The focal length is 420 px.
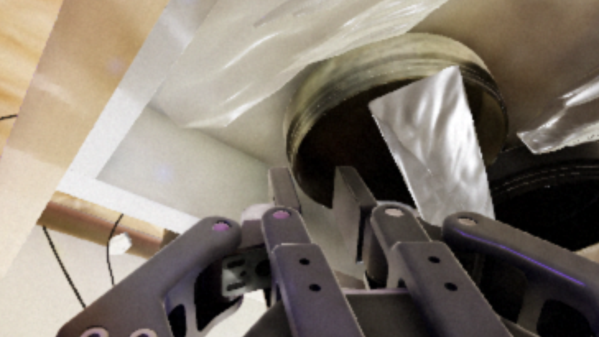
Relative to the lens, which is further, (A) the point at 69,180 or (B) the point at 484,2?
(B) the point at 484,2

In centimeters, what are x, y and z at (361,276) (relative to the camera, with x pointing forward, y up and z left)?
(25.0, -6.1, -3.2)

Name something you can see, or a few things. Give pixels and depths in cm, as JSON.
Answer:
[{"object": "silvery packet", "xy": [428, 114], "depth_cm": 18.8}]

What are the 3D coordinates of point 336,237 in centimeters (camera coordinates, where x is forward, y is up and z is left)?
(25.5, -4.0, -1.9)

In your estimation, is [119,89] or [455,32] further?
[455,32]

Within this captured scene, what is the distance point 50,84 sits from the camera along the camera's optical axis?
88 millimetres

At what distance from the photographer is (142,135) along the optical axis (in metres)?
0.192

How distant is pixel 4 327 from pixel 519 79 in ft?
4.498

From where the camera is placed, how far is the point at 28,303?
115.8 centimetres

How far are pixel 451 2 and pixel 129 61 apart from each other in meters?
0.144

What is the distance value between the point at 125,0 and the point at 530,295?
115 mm

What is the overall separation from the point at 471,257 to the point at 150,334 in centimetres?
8.7

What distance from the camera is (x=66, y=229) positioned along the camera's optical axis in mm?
1362

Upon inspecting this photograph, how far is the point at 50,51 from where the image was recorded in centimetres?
8.2

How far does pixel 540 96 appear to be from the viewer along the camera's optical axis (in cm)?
23.2

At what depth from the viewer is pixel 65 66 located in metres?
0.086

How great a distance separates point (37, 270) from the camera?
1223 millimetres

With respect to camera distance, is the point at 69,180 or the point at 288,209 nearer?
the point at 288,209
